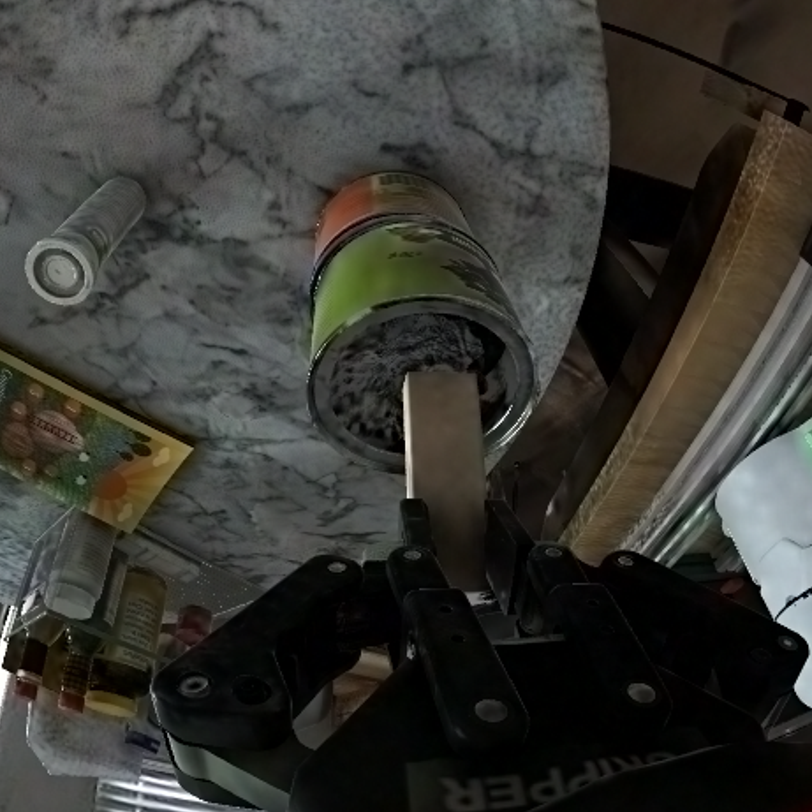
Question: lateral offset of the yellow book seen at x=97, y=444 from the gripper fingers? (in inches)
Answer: It's 9.2 inches to the left.

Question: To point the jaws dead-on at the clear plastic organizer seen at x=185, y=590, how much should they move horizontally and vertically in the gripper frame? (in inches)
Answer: Shift 7.6 inches to the left and 8.0 inches down.

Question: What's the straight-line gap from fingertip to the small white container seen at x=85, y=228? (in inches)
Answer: Something like 7.7 inches.

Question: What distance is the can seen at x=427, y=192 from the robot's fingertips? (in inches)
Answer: Something like 6.3 inches.

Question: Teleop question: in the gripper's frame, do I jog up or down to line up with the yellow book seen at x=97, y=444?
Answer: It's down.

